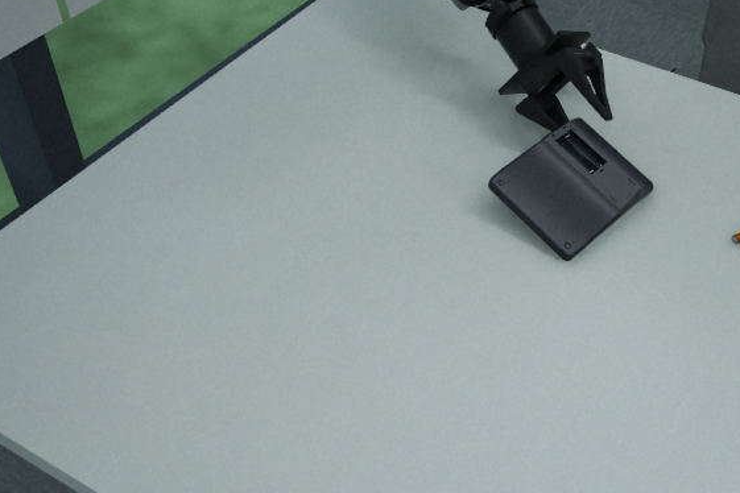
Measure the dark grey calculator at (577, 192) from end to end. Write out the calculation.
Real size ≈ 11.8 cm
Edge pixels: (531, 146), (610, 225)
Size in the image = √((610 - 531)² + (225 - 146)²) = 112 px
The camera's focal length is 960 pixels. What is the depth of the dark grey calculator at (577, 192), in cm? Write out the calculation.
Distance = focal length × real size / size in the image = 960 × 11.8 / 112 = 101.1 cm
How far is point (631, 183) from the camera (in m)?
1.011
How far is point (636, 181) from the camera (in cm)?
102.2
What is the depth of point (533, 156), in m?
1.013
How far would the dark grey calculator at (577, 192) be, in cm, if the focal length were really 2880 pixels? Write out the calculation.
Distance = focal length × real size / size in the image = 2880 × 11.8 / 112 = 303.4 cm
